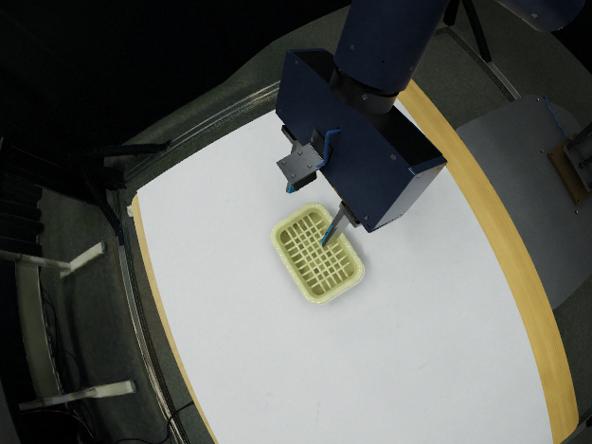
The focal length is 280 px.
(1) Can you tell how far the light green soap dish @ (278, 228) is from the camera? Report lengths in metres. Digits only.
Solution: 0.380
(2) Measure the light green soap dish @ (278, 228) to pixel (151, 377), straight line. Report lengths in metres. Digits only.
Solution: 1.119
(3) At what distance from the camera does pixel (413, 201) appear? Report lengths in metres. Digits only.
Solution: 0.213
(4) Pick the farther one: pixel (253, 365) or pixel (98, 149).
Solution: pixel (98, 149)
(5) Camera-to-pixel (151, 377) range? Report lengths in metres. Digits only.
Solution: 1.016
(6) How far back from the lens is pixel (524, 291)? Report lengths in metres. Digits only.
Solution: 0.325
